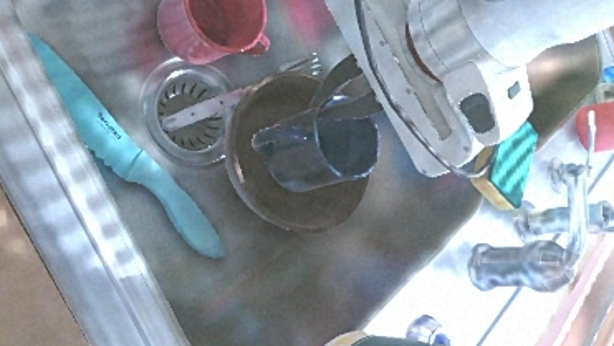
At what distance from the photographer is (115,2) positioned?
509 millimetres

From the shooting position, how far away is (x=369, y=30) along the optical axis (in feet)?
1.38

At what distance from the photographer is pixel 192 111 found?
1.809 ft

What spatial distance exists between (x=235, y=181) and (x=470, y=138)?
0.24 metres

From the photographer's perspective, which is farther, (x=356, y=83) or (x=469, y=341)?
(x=356, y=83)

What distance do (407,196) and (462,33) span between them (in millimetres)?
275

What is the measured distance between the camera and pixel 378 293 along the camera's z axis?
17.21 inches

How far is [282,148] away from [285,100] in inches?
3.54

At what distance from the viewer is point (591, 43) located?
75.7cm

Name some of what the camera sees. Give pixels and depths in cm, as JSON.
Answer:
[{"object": "sink drain strainer", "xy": [153, 121], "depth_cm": 52.7}, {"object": "red mug", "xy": [194, 28], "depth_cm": 47.7}, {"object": "dark mug", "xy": [320, 159], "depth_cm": 49.9}, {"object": "blue knife", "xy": [133, 159], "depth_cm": 49.4}]

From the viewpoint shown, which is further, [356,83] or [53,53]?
[356,83]

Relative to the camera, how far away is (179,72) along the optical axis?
0.55m

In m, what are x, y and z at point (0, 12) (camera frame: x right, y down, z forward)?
(-0.162, -0.087, 0.280)

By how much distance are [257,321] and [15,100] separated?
0.28m

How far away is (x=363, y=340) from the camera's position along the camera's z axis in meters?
0.36

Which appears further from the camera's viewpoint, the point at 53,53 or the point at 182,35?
the point at 182,35

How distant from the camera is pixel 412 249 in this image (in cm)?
48.5

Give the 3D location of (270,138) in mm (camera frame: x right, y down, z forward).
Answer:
(-33, -35, 495)
